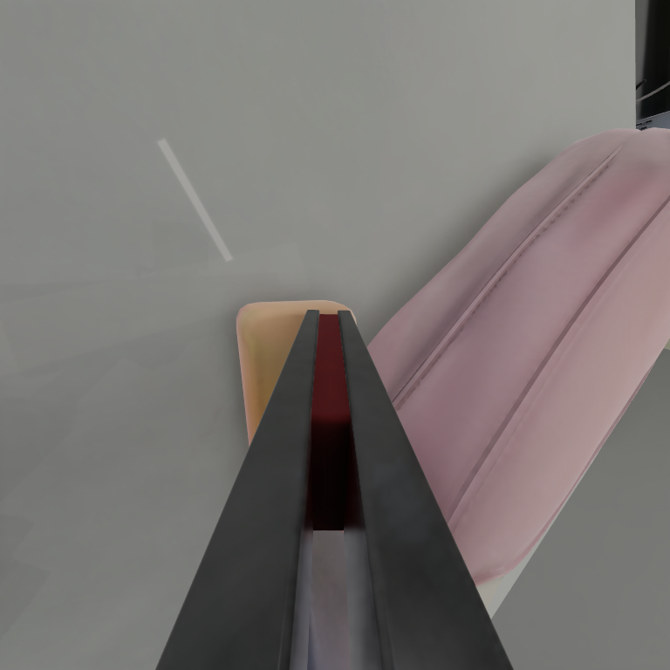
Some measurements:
> Give the depth of pixel (523, 222) relative to the camera. Tell me briefly.
99 millimeters or so.
> How far back from the lens is pixel (588, 441)? Tell me briefly.
104 millimeters, roughly.
> Give me the depth of pixel (273, 378). Tell me briefly.
I'd estimate 76 millimeters.
> Let me know the depth of pixel (423, 464). Tell me briefly.
That's 61 millimeters.
